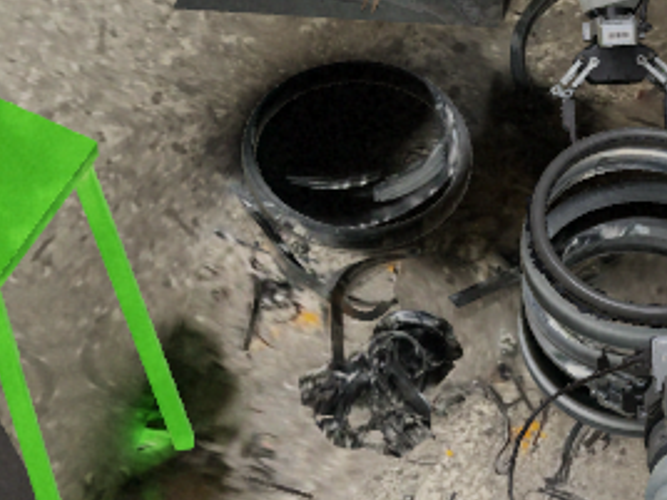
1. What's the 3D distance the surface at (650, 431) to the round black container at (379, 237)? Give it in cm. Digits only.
52
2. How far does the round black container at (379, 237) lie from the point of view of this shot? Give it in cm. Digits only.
372
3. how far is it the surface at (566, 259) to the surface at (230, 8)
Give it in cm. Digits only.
54
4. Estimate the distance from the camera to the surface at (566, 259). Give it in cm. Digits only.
370
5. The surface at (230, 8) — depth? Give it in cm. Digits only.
394
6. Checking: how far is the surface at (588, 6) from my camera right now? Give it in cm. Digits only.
366
